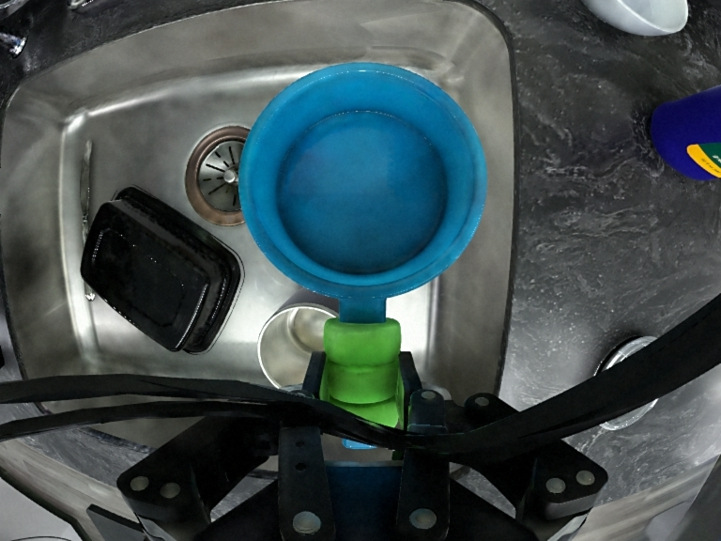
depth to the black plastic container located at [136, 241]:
32 cm
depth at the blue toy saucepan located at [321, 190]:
19 cm
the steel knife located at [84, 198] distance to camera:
36 cm
